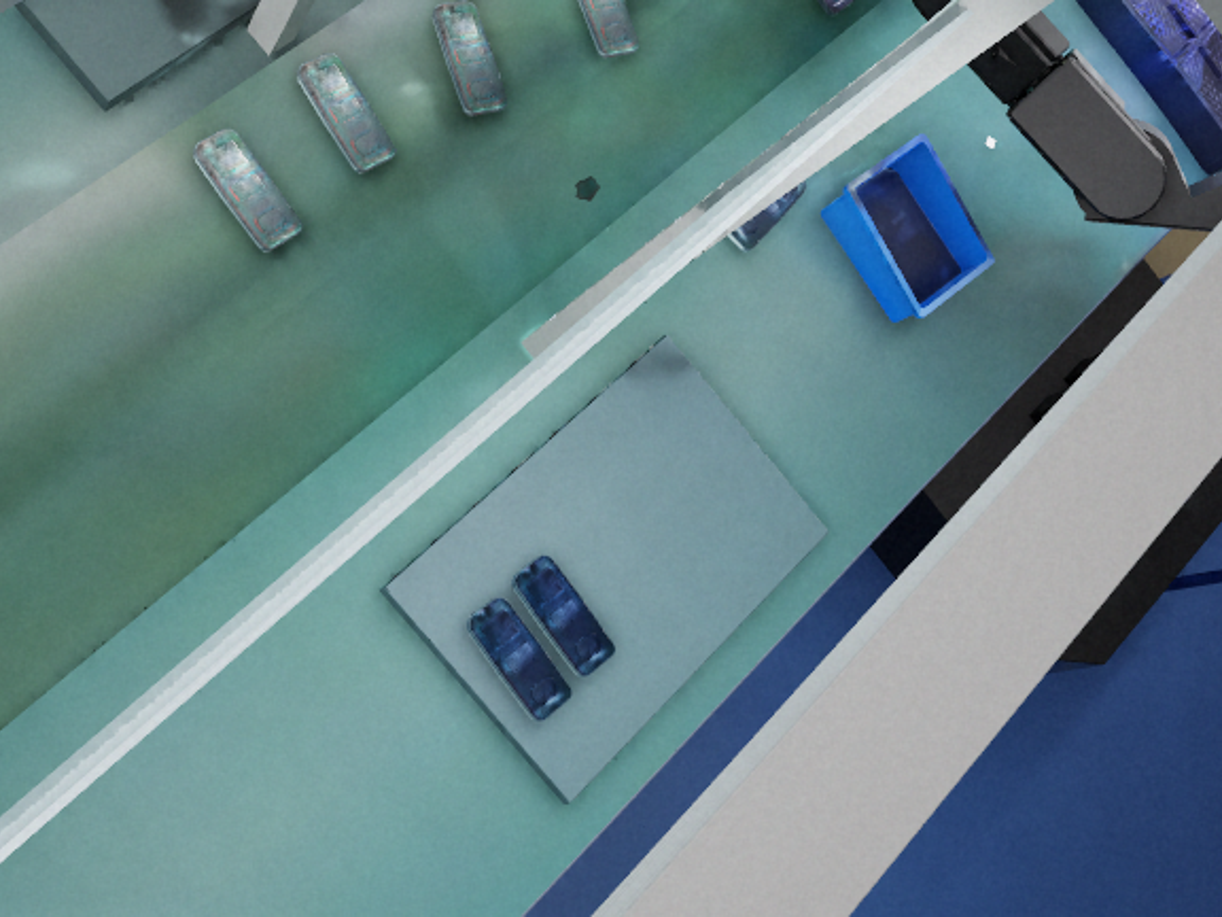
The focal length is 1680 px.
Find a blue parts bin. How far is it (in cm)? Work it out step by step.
Position in the image: (921, 179)
Edge pixels: (869, 169), (953, 294)
Apparent size = √((953 − 869)² + (294 − 169)²) = 151 px
Real size ≈ 16.1 cm
Depth = focal length × real size / apparent size = 1680 × 16.1 / 151 = 179.1 cm
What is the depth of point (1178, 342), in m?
0.802
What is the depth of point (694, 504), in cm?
163.7
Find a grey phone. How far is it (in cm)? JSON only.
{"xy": [476, 49], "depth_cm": 166.0}
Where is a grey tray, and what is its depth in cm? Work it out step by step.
Position in the image: (720, 521)
Edge pixels: (520, 462), (701, 666)
Apparent size = √((701 − 520)² + (666 − 462)²) = 273 px
Real size ≈ 26.1 cm
Depth = focal length × real size / apparent size = 1680 × 26.1 / 273 = 160.6 cm
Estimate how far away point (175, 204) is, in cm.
151.2
